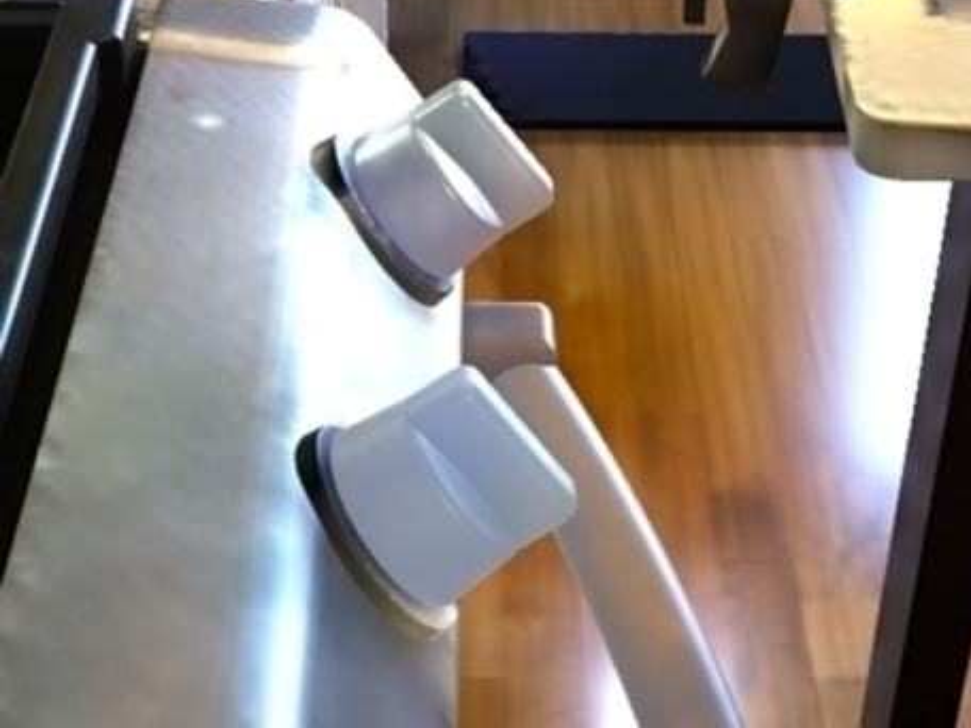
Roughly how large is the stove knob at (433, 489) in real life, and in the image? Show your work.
Real size ≈ 4.0 cm
Edges: (364, 541), (523, 425)
Size in pixels = √((523 - 364)² + (541 - 425)²) = 197 px
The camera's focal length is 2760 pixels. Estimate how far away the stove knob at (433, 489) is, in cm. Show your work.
Distance = focal length × real size / size in pixels = 2760 × 4.0 / 197 = 56.0 cm
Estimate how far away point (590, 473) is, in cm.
72.7
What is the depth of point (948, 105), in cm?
84.8
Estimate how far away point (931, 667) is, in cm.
142.6
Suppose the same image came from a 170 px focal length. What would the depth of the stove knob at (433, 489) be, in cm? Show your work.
Distance = focal length × real size / size in pixels = 170 × 4.0 / 197 = 3.5 cm
